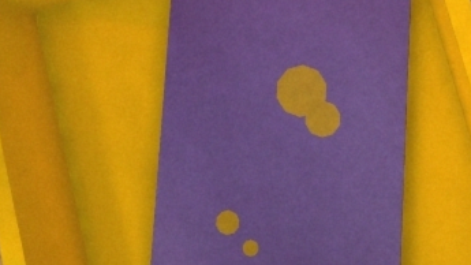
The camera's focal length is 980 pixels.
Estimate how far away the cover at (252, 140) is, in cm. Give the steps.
Actual size ≈ 13.0 cm
Edges: (160, 137), (405, 146)
Size in the image = √((405 - 160)² + (146 - 137)²) = 245 px
Depth = focal length · actual size / size in the image = 980 · 13.0 / 245 = 52.0 cm
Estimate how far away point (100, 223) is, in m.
0.53
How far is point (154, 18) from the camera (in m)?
0.55
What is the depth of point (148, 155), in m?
0.53
